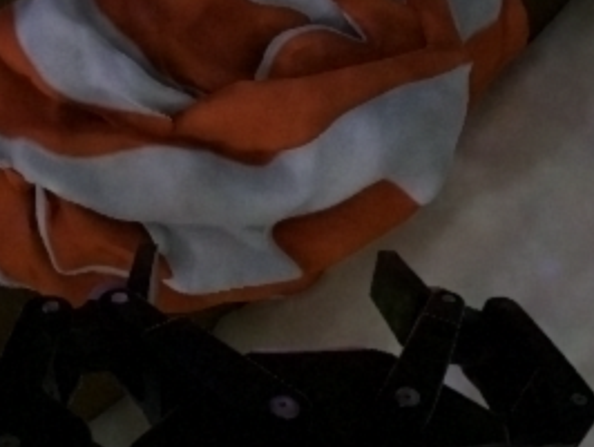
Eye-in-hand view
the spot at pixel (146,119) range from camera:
0.219 metres.
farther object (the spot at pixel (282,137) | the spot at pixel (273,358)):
The spot at pixel (282,137).
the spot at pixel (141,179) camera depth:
0.232 metres.
